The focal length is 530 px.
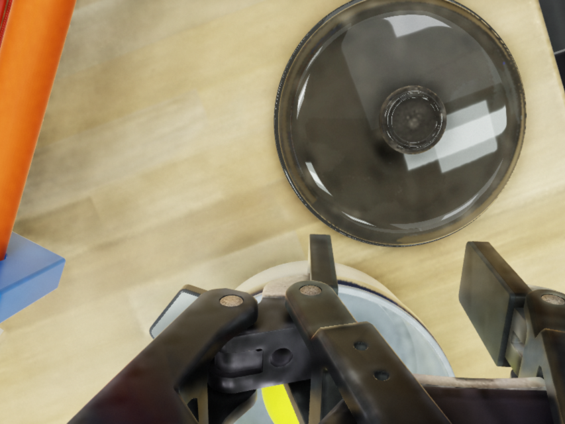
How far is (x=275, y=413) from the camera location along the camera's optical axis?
238 mm

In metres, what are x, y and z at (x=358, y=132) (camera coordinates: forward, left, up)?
(0.246, -0.035, 0.037)

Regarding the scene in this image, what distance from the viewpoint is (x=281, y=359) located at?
126 millimetres

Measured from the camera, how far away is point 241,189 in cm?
27.0

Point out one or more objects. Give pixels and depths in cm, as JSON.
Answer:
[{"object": "black pot lid", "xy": [415, 159], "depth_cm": 24.7}]

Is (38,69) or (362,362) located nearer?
(362,362)

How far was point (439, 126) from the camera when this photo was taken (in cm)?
22.9

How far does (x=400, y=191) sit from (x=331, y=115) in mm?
49

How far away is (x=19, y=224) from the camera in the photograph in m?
0.28

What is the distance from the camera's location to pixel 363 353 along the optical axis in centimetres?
9.4

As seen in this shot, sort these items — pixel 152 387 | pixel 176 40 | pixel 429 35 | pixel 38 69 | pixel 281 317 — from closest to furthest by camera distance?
pixel 152 387, pixel 281 317, pixel 38 69, pixel 429 35, pixel 176 40

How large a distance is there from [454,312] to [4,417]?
0.25m

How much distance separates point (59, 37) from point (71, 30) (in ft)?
0.22

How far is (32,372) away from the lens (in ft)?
0.94

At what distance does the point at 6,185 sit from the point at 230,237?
10.7 centimetres

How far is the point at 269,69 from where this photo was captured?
0.860ft

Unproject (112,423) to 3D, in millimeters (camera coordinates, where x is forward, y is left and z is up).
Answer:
(83, 26, -33)

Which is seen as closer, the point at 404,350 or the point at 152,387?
the point at 152,387
